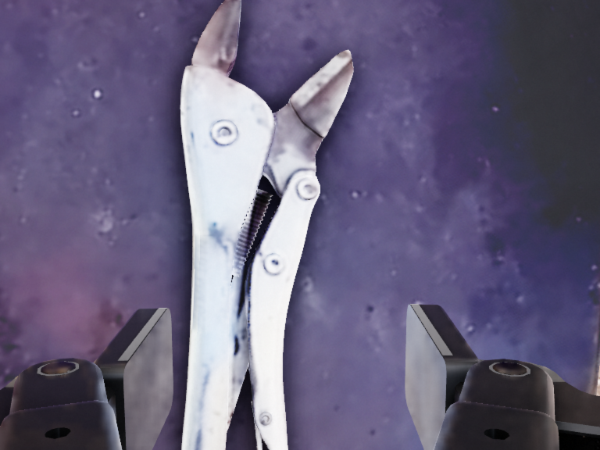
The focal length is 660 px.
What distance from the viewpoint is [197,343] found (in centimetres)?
24.1

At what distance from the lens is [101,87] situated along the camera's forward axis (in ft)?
0.857

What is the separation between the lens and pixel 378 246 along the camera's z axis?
266mm

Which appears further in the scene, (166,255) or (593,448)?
(166,255)

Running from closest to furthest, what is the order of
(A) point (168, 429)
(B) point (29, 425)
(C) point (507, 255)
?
(B) point (29, 425) → (A) point (168, 429) → (C) point (507, 255)

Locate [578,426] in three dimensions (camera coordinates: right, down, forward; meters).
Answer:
(0.037, 0.027, 0.087)

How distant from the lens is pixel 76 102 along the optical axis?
260 mm

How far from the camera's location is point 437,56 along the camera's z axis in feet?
0.908

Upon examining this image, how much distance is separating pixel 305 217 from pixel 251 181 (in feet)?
0.080

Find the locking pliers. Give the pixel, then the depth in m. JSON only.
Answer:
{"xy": [283, 141], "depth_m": 0.255}

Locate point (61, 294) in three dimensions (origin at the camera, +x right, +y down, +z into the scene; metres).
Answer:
(-0.091, 0.026, 0.252)

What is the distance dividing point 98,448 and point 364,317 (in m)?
0.206

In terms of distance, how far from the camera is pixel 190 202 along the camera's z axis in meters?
0.252

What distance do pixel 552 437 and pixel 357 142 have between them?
0.692 feet

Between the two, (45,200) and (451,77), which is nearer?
(45,200)

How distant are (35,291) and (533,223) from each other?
0.201 meters

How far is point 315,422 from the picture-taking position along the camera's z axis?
25.7cm

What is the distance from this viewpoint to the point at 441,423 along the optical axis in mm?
105
